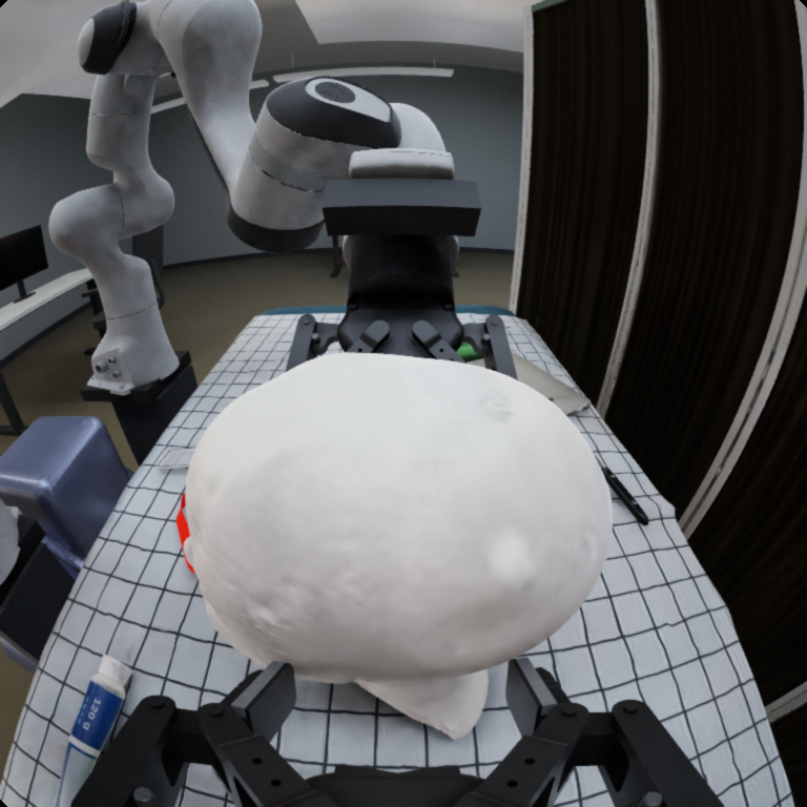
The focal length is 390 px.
Q1. Estimate how far from the lens the silver ladle is. Give it in centimeters. Round it. Write numbers in words.
A1. forty centimetres

Q2. How far above or below the gripper's pointing line does the silver ladle sit in the in-hand camera (centimeters)? Round it. Write numbers in words.
A2. up: two centimetres

